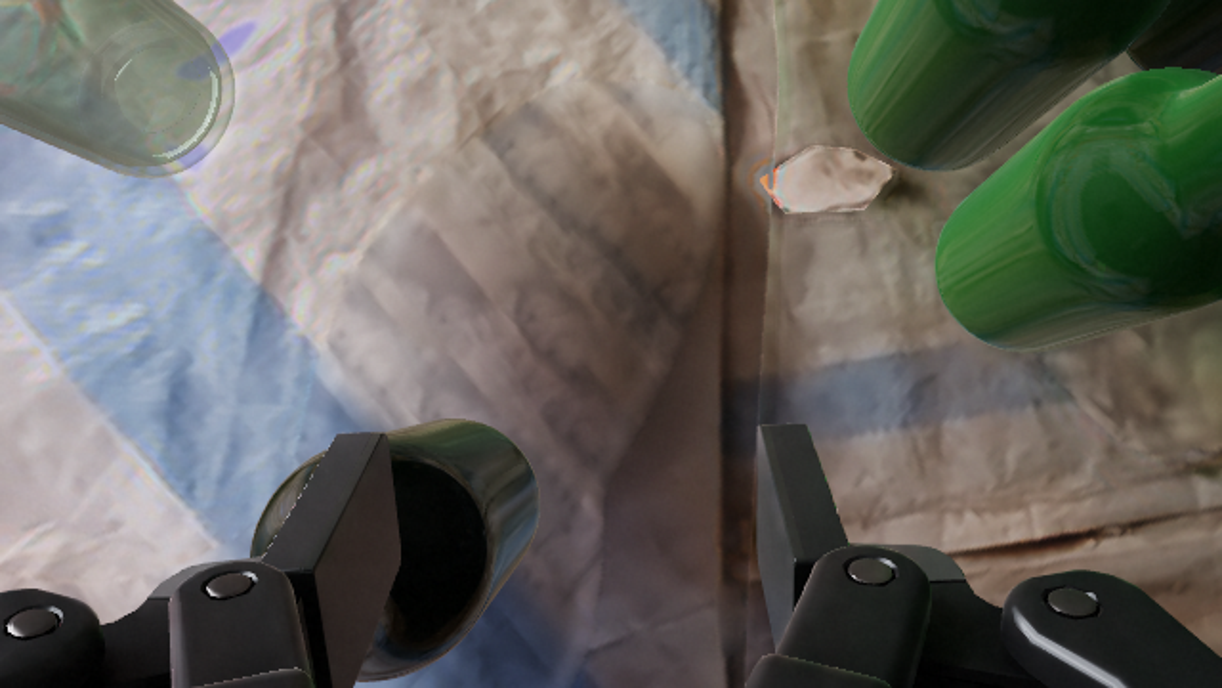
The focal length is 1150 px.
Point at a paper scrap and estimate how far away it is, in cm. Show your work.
Location: (837, 186)
Edge pixels: (759, 181), (891, 176)
Apparent size = √((891 − 759)² + (181 − 176)²) = 132 px
Actual size ≈ 5.3 cm
Depth = focal length × actual size ÷ apparent size = 1150 × 5.3 ÷ 132 = 46.2 cm
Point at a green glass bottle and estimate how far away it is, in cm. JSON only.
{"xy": [1083, 193], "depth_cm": 30.9}
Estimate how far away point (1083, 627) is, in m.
0.10
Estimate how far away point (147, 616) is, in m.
0.12
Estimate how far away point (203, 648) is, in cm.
10.6
